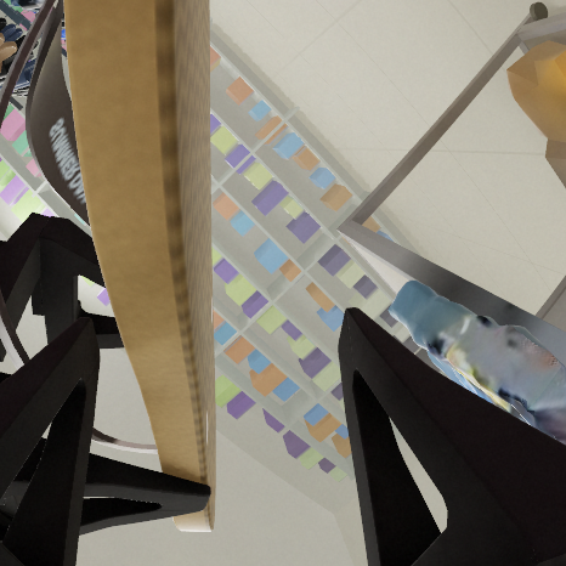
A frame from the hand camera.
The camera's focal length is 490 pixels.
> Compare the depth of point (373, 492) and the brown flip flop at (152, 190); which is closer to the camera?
brown flip flop at (152, 190)
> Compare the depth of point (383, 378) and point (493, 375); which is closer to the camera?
point (383, 378)
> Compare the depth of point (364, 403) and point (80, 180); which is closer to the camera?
point (364, 403)
